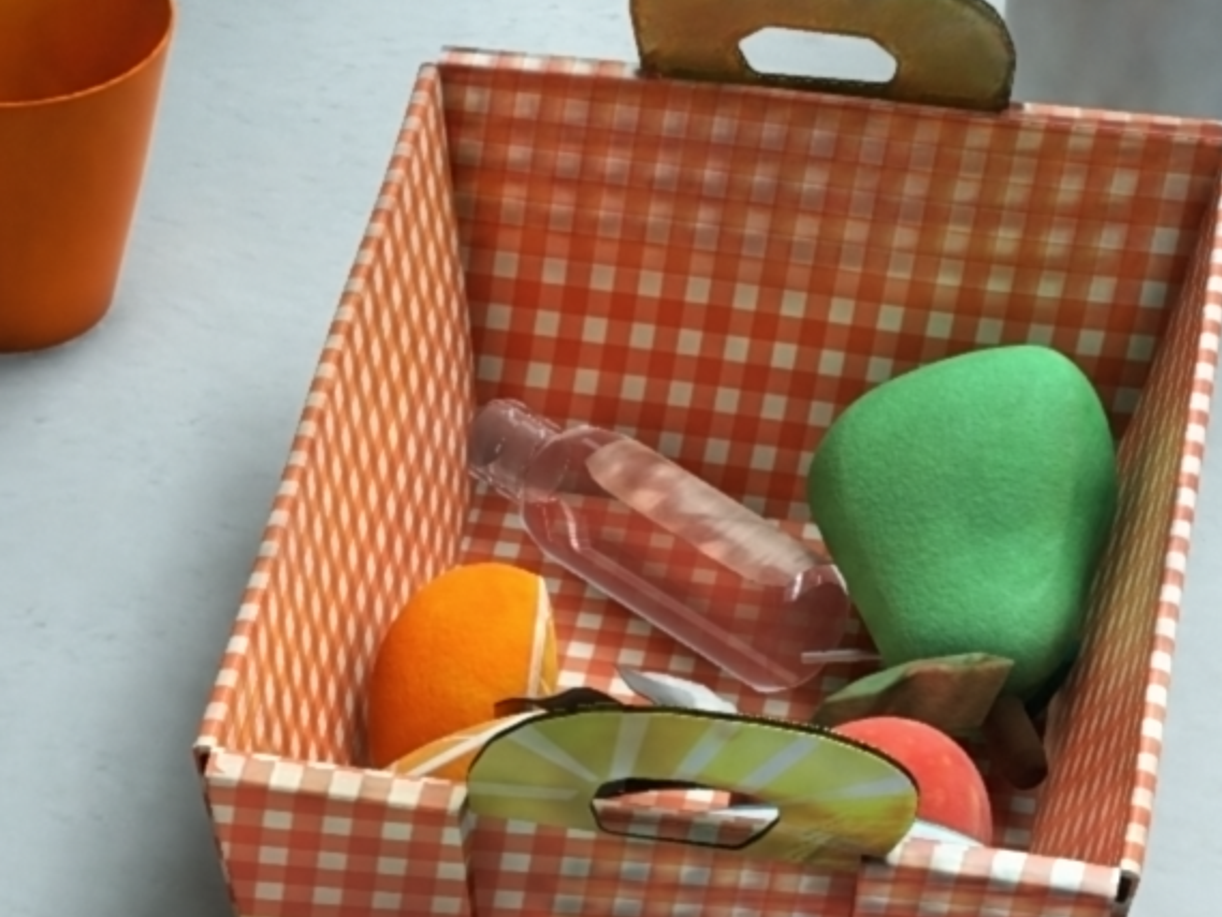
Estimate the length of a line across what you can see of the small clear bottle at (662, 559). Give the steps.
Real size ≈ 3.1 cm
Opposite edges: (631, 608), (710, 485)
Apparent size = √((710 − 631)² + (608 − 485)²) = 146 px
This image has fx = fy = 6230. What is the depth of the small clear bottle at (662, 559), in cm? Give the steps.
Depth = focal length × real size ÷ apparent size = 6230 × 3.1 ÷ 146 = 132.3 cm
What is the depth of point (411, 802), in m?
1.145
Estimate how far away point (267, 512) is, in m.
1.384
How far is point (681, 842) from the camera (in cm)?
114.4
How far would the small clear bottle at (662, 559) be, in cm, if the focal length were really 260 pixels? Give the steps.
Depth = focal length × real size ÷ apparent size = 260 × 3.1 ÷ 146 = 5.5 cm
